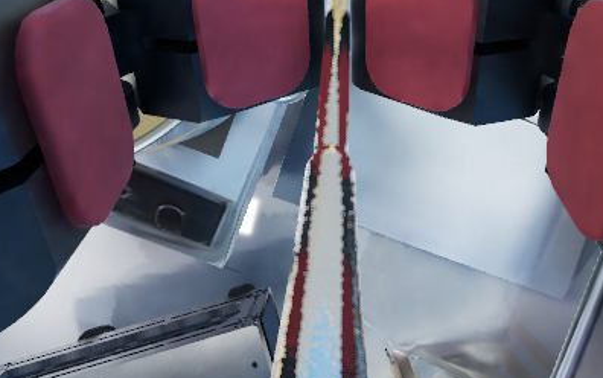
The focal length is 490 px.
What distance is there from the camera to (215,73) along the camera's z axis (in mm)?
113

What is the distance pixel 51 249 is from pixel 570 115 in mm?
82

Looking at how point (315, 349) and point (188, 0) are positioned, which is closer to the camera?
point (315, 349)

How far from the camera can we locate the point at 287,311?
65 millimetres

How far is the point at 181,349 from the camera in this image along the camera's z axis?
792 mm

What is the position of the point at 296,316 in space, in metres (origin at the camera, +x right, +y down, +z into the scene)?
(0.000, 0.016, 0.063)

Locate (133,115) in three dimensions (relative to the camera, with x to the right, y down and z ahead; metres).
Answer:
(-0.040, -0.018, 0.122)

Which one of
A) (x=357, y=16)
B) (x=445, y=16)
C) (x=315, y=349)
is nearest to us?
(x=315, y=349)

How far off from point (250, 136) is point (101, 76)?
0.567 m

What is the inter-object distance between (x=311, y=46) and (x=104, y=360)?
833 millimetres

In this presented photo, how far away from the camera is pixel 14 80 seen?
0.214 feet

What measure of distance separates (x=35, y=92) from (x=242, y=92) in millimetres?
58

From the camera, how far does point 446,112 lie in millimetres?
115

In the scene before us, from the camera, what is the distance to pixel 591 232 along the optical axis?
70 millimetres

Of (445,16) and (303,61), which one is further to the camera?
(303,61)

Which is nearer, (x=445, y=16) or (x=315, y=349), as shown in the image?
(x=315, y=349)

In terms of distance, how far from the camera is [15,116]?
66 mm

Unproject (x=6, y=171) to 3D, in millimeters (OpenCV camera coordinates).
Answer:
(-39, -3, 70)

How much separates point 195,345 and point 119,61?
28.95 inches

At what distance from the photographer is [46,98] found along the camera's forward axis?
0.068 m

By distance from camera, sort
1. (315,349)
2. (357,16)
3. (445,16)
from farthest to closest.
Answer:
(357,16), (445,16), (315,349)

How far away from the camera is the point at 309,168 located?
0.084 metres
